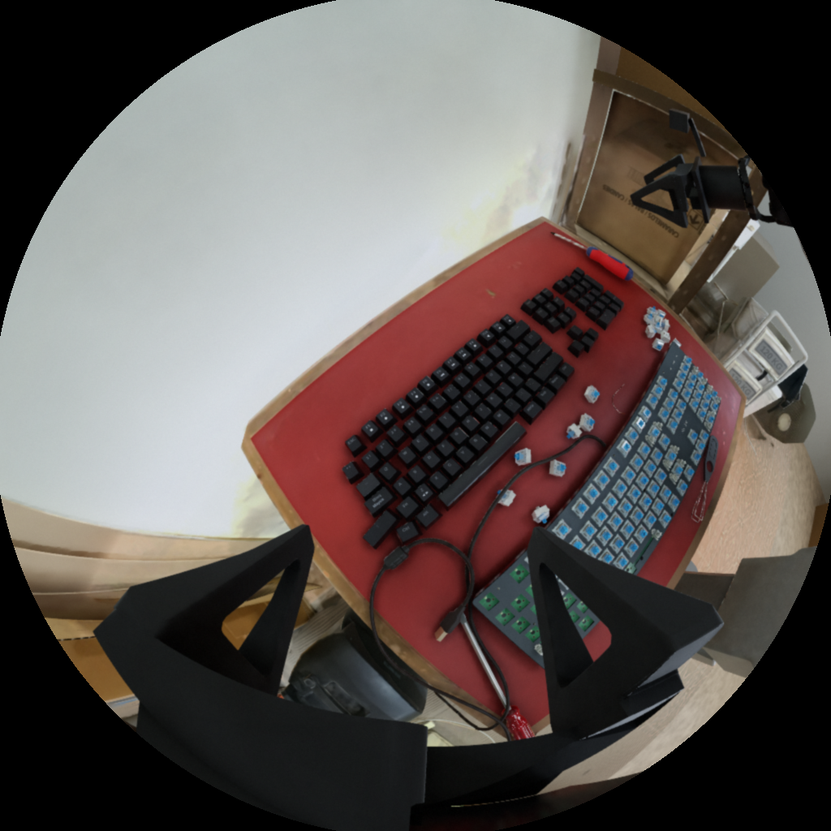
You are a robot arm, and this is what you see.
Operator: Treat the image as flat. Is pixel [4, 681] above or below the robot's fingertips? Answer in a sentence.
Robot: Pixel [4, 681] appears below the robot's fingertips in the image.
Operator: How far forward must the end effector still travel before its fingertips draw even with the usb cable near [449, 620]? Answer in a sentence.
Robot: Projected onto the approach axis, the distance from the fingertips to the usb cable near [449, 620] comes to 0.067 meters.
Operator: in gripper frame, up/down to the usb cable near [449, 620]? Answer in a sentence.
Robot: In the eye-in-hand camera, the up/down gap between the gripper's aim and the usb cable near [449, 620] is 0.173 meters down.
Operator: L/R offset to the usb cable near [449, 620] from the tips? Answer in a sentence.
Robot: The sideways correction needed to align the end effector with the usb cable near [449, 620] is 0.027 meters to the right.
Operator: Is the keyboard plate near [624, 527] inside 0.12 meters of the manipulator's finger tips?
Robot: No
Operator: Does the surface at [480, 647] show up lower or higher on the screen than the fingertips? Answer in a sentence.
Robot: In the picture, the surface at [480, 647] appears lower than the fingertips.
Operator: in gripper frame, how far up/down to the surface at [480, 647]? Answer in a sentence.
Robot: In gripper coordinates, the vertical correction needed to align with the surface at [480, 647] is 0.208 meters down.
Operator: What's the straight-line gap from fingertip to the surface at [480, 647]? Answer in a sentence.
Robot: The distance from the fingertips to the surface at [480, 647] is 0.223 meters.
